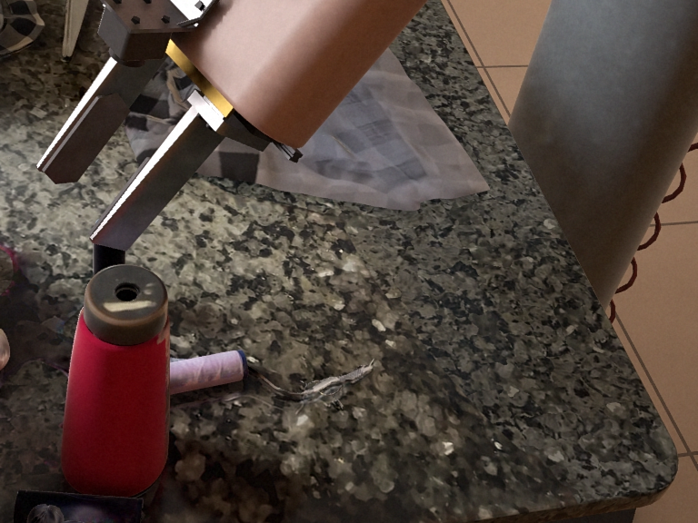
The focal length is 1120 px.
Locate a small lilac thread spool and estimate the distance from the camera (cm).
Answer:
(198,375), 58.4 cm

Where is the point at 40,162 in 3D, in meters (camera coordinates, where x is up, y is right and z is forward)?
(0.050, -0.156, 0.566)

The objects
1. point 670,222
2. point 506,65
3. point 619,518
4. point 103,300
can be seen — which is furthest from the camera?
point 506,65

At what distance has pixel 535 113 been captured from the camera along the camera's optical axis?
107.5cm

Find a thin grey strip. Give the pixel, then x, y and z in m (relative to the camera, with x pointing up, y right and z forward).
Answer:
(357,371), at (-0.061, 0.005, 0.620)

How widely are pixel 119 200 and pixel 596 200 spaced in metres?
0.652

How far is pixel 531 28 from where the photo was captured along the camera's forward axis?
7.570 feet

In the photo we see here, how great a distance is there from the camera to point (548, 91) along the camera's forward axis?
104.9 centimetres

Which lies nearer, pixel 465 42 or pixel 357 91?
pixel 357 91

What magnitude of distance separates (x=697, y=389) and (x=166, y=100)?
3.952 feet

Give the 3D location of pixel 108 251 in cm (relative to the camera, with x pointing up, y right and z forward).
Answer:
(0.5, -12.6, 58.8)

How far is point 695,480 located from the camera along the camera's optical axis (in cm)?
158.0

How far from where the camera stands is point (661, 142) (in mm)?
1037

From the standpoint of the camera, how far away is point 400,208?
71.6 cm

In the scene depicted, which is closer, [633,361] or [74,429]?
[74,429]

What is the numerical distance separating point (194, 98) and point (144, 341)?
11.7cm

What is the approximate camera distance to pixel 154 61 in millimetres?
564

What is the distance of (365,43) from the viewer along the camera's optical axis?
489 mm

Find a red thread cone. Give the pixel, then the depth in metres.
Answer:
[124, 444], 0.504 metres

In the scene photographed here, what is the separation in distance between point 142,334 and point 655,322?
4.727ft
